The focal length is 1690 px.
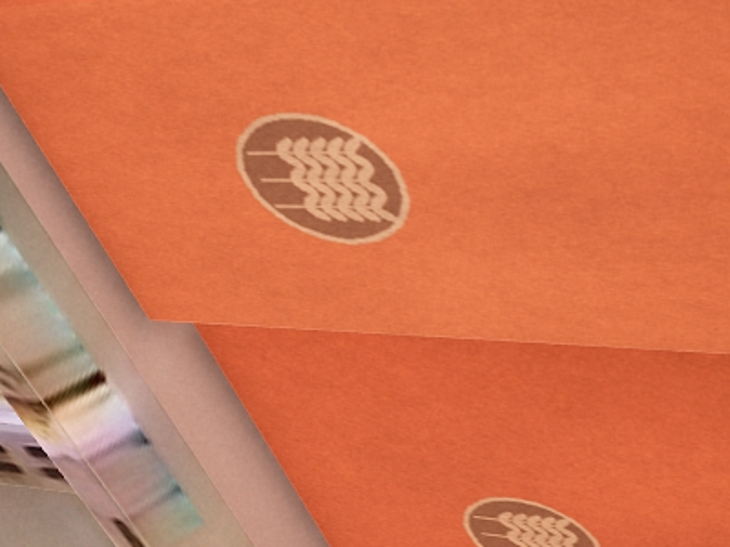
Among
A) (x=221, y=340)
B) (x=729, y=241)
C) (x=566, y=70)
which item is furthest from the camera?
(x=221, y=340)

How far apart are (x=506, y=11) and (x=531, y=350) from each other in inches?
5.65

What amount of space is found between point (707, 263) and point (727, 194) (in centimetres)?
2.6

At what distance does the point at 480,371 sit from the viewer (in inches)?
19.98

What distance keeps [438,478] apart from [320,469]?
4.6 centimetres

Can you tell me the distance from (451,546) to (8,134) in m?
0.23

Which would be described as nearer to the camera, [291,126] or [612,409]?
[291,126]

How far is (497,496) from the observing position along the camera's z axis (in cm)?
55.9

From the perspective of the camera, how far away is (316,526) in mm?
622

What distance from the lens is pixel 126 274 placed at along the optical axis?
0.51 metres

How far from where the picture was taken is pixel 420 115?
16.06 inches

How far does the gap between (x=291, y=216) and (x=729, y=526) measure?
174 mm

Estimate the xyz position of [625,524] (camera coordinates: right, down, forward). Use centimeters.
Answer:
(8.2, 8.0, 54.4)

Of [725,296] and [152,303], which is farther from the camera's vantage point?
[152,303]

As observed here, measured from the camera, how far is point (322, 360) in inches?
21.00

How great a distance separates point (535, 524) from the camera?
56.4 centimetres

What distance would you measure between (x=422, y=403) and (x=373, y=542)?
0.10 m

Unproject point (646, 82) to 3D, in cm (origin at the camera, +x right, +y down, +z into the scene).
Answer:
(6.2, -4.2, 37.5)

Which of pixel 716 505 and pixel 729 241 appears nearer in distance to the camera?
pixel 729 241

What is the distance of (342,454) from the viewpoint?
1.882ft

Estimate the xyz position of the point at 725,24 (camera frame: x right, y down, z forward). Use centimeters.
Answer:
(7.4, -5.1, 35.5)

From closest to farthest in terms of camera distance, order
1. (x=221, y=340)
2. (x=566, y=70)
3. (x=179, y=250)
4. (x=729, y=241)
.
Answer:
(x=566, y=70) < (x=729, y=241) < (x=179, y=250) < (x=221, y=340)

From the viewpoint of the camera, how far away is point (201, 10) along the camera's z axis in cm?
40.6
